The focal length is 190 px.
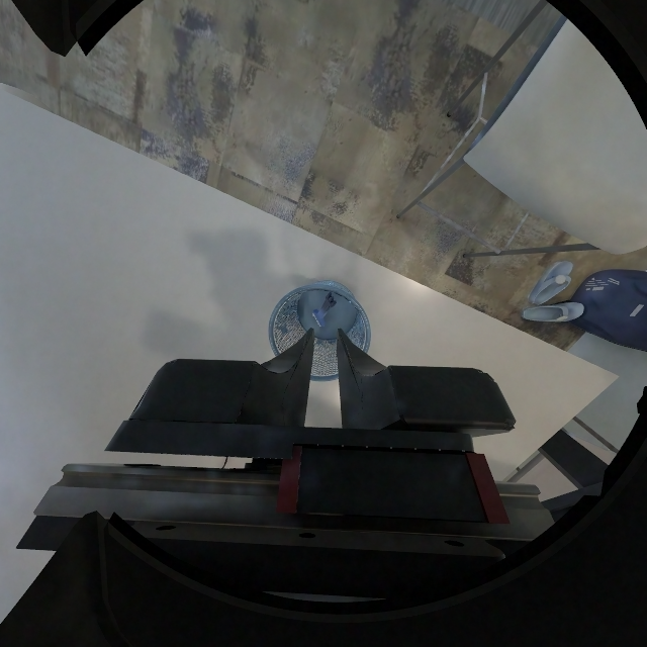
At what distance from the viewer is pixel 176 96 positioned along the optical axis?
1.062 metres

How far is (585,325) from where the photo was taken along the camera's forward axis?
1095 millimetres

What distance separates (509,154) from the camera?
1.450 feet

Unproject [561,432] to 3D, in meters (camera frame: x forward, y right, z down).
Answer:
(0.374, 0.464, 0.212)

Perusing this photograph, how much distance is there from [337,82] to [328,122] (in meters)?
0.167

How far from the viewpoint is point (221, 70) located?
1010mm

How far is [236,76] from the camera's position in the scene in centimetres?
101.2

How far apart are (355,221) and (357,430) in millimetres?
1306

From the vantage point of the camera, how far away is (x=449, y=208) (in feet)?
3.588

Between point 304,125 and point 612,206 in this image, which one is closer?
point 612,206

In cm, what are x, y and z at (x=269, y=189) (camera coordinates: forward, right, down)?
(115.2, -32.5, -80.4)

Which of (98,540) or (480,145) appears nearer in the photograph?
(98,540)

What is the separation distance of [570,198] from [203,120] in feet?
5.402

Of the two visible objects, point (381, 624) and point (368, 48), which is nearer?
point (381, 624)

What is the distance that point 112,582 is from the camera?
0.032ft

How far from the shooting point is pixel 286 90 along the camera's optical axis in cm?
100.9

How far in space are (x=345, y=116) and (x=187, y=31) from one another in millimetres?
899

